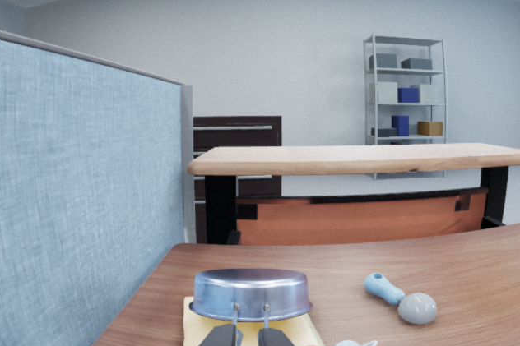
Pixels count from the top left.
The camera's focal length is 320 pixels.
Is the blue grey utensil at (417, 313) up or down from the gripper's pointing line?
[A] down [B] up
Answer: A
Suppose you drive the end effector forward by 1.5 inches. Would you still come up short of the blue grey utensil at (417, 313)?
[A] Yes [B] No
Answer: A
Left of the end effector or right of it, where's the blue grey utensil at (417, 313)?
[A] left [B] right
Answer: B
